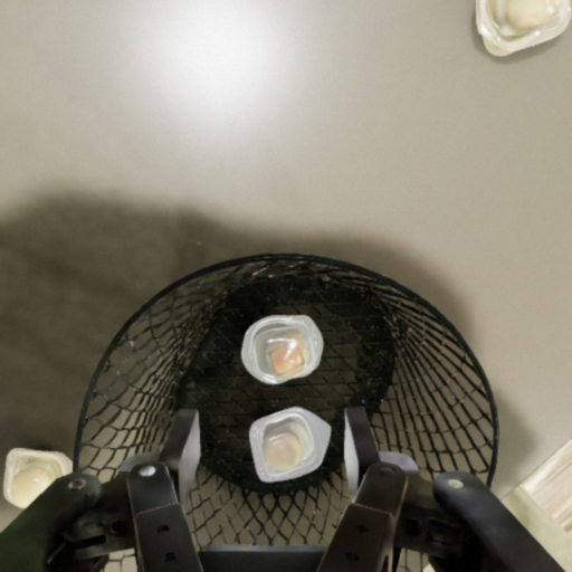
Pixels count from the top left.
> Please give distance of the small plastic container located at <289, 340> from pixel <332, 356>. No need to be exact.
4 centimeters.
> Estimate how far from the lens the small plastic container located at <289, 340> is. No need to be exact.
26 centimeters.
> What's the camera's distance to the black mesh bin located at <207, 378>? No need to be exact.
29 centimeters.
